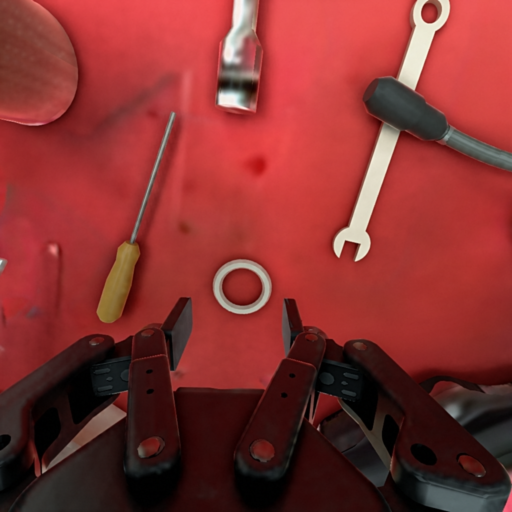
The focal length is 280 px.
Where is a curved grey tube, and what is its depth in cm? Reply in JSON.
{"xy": [381, 96], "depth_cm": 14.3}
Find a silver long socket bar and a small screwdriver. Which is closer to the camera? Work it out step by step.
Silver long socket bar: pixel (235, 71), depth ≈ 14.3 cm
Small screwdriver: pixel (120, 273), depth ≈ 18.5 cm
Comparison: 14.3 < 18.5
Closer to the camera: silver long socket bar
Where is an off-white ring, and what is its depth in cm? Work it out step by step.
Pixel: (222, 271)
Edge pixels: (213, 286), (271, 286)
Span in pixels = 271 - 213 = 58 px
Real span ≈ 4.0 cm
Distance = focal length * real span / span in pixels = 280 * 4.0 / 58 = 19.3 cm
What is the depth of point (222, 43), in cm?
14.4
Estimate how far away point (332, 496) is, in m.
0.062
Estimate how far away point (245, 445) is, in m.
0.066
